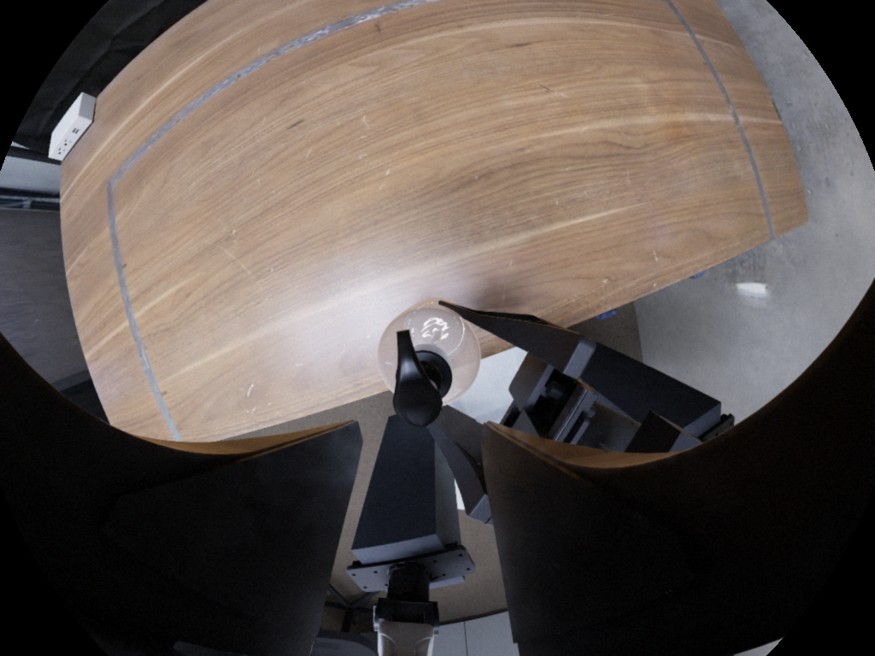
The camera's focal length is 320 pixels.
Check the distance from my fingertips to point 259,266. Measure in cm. Distance from the claw tips to point 259,266 is estimated at 31.4 centimeters.
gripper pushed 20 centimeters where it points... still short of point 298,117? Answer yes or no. Yes.
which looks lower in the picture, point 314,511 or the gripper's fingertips Point 314,511 is lower in the picture.
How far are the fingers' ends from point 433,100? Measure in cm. Point 433,100 is located 34.7 centimeters from the end effector's fingertips.
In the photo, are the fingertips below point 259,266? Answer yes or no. Yes.
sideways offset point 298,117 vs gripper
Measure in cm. The side offset from the fingertips to point 298,117 works out to 15.7 centimeters to the left.
